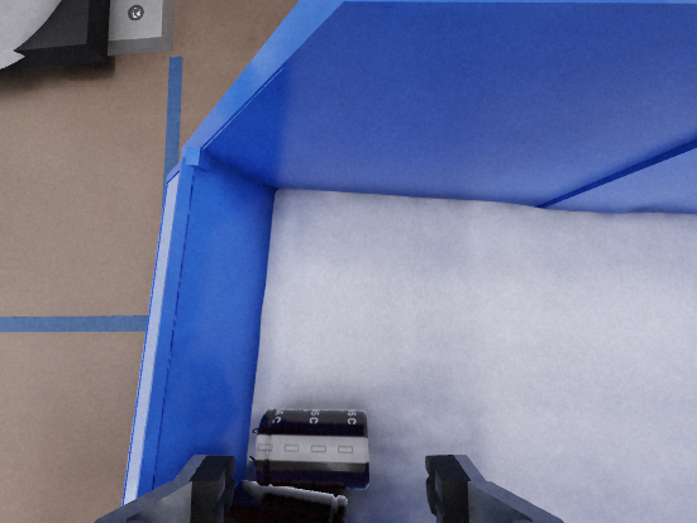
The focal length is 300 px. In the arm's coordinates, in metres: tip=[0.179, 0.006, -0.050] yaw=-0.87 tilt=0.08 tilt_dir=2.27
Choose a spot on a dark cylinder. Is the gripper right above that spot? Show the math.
Dark cylinder: at (340, 455)
Going straight down, the gripper lands at: (331, 464)
Gap right in the image ≈ 0.004 m
Gap up in the image ≈ 0.003 m
Image right, in the arm's axes = (cos(yaw), sin(yaw)) = (cos(-0.87), sin(-0.87)) = (0.645, -0.764)
Image up, in the arm's axes = (-sin(yaw), cos(yaw)) = (0.764, 0.645)
Move = gap right × image right + gap up × image up = 0.004 × (0.645, -0.764) + 0.003 × (0.764, 0.645) = (0.005, -0.001) m
New position = tip + move = (0.179, 0.006) + (0.005, -0.001) = (0.184, 0.005) m
Distance to move = √(0.005² + (-0.001)²) = 0.005 m
Lined up (within 0.02 m)? 0.005 < 0.02, so yes
